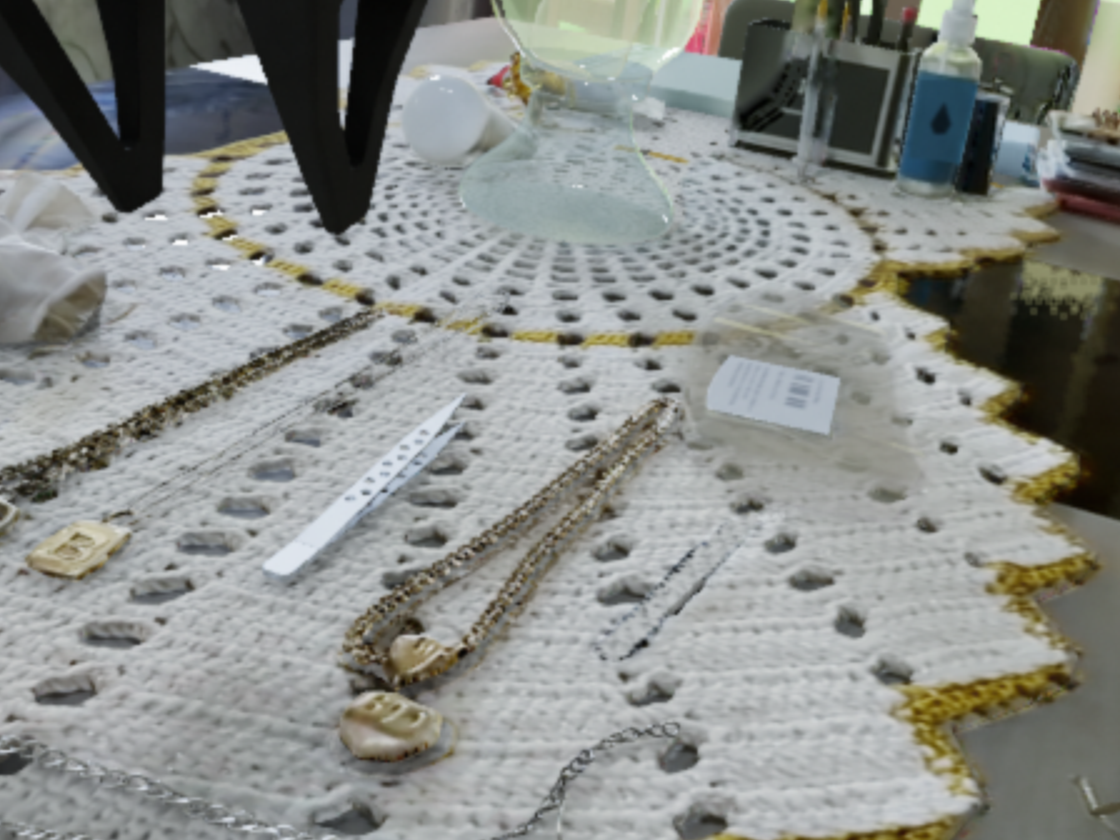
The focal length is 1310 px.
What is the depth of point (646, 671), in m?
0.396
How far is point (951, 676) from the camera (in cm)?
41.7
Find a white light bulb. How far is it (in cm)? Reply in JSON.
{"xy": [451, 133], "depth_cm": 88.6}
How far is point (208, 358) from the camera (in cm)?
56.4
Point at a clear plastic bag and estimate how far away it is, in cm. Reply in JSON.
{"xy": [803, 441], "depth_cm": 56.7}
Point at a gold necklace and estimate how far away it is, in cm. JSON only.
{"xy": [423, 653], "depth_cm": 37.5}
